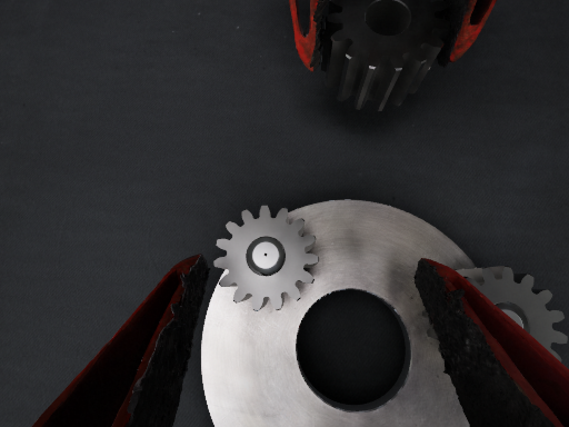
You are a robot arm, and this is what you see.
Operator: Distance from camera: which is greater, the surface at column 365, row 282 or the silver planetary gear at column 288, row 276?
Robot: the surface at column 365, row 282
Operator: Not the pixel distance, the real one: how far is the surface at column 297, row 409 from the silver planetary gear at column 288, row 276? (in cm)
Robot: ~6.1 cm
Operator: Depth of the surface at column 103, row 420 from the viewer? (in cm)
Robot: ~6.0 cm
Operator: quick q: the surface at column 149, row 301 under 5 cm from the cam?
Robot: no
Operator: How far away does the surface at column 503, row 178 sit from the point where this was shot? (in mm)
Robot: ~158 mm
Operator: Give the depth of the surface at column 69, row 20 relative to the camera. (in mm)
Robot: ~192 mm
